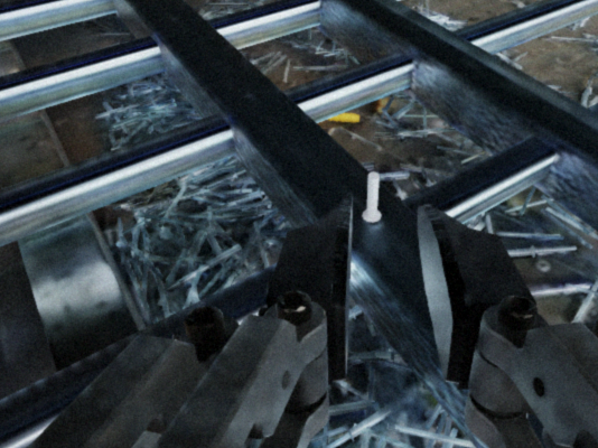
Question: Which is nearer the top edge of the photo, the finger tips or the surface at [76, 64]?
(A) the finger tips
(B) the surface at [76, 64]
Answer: B

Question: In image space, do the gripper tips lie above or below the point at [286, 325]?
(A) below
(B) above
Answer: B

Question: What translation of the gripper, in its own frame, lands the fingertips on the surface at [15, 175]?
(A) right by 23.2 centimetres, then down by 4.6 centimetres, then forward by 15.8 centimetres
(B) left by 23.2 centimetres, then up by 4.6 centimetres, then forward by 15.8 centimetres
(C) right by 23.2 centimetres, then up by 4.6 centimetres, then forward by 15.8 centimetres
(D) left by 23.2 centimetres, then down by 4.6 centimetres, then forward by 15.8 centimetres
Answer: D

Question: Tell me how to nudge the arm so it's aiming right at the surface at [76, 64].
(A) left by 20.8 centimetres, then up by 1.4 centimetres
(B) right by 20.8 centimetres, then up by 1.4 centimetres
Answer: A

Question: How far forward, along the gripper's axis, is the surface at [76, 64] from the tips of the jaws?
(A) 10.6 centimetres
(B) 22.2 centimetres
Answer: B

